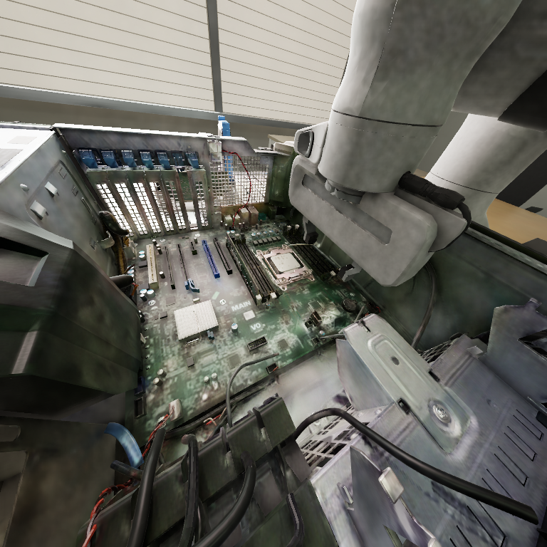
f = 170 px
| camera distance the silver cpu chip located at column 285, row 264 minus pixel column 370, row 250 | 12.1 centimeters. |
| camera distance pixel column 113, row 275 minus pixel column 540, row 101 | 10.2 centimeters. |
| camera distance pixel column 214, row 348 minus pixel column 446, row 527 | 11.5 centimeters. |
